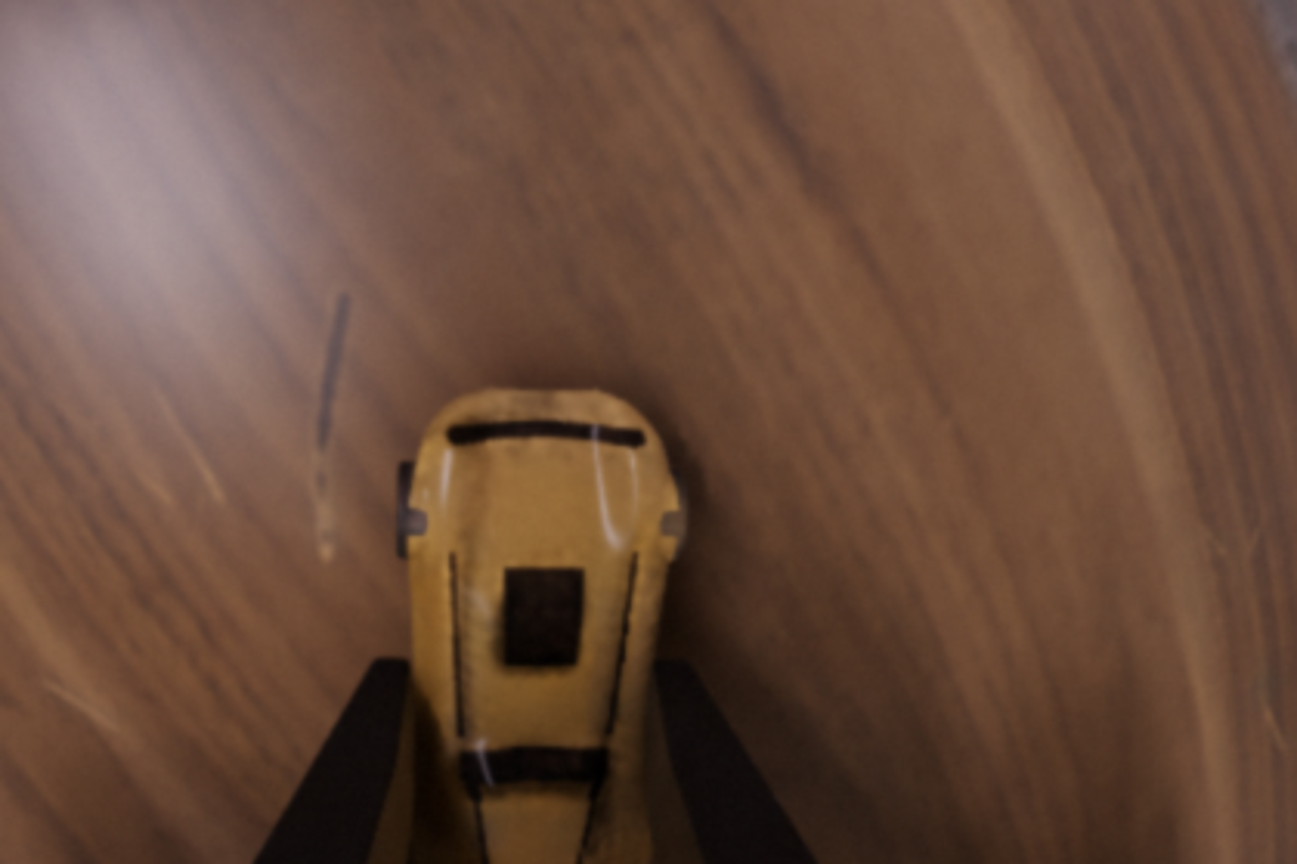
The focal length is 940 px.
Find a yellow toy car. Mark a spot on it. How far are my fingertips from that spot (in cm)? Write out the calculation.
Where the fingertips would meet: pixel (515, 682), depth ≈ 10.6 cm
Yellow toy car: pixel (527, 701), depth ≈ 10.0 cm
Forward = object depth − fingertip depth = 10.0 − 10.6 = -0.6 cm
Right of the fingertips ≈ 0.1 cm
Down from the fingertips ≈ 0.0 cm
Total distance = √(forward² + right² + down²) = √((-0.6)² + 0.1² + 0.0²) = 0.6 cm
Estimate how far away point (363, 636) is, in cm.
13.5
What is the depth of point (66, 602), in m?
0.129
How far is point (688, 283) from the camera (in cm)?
13.3
